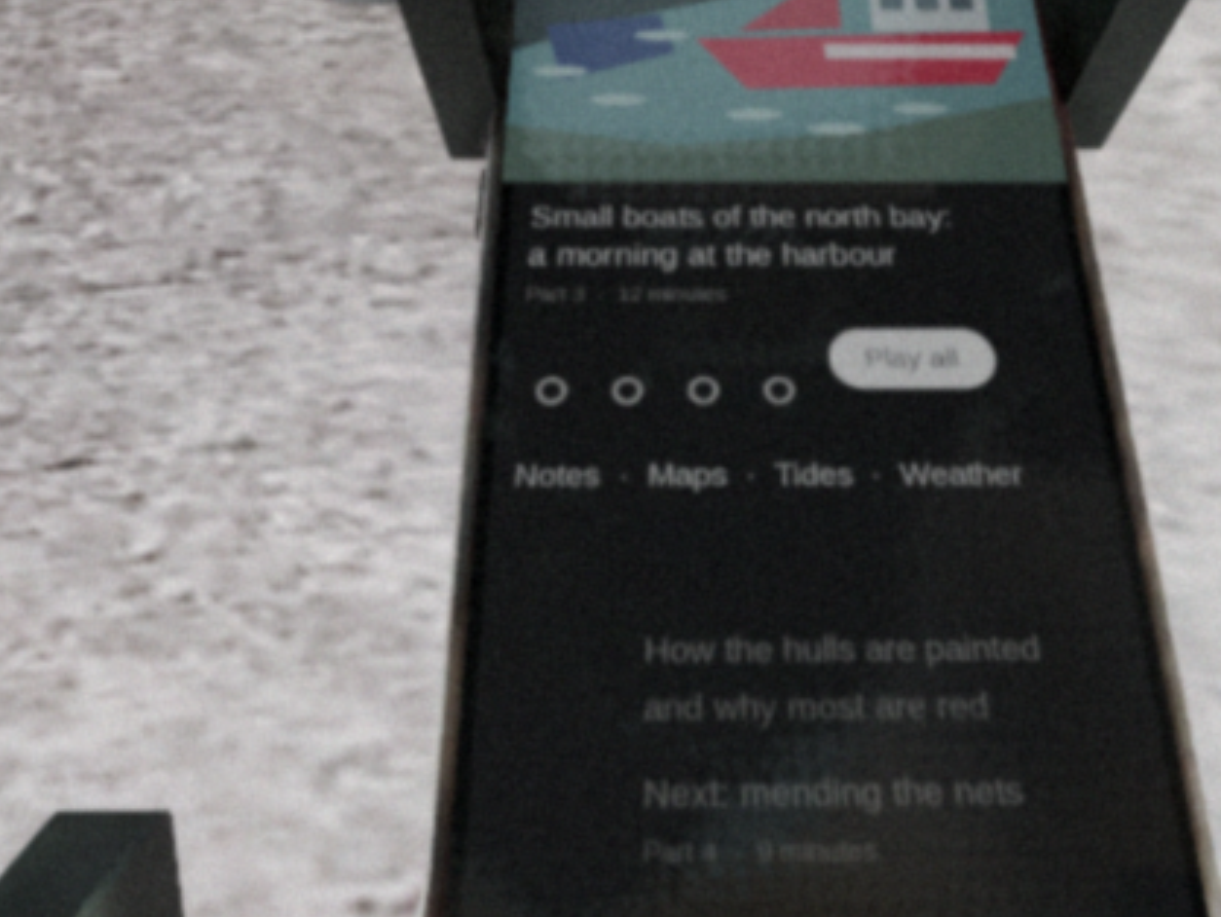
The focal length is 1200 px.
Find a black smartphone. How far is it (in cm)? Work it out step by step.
Location: (793, 451)
Edges: (461, 454), (1136, 454)
Span in pixels = 1136 − 461 = 675 px
Physical span ≈ 7.1 cm
Distance = focal length × physical span / span in pixels = 1200 × 7.1 / 675 = 12.6 cm
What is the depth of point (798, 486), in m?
0.124
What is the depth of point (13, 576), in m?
0.212
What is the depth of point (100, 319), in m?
0.238
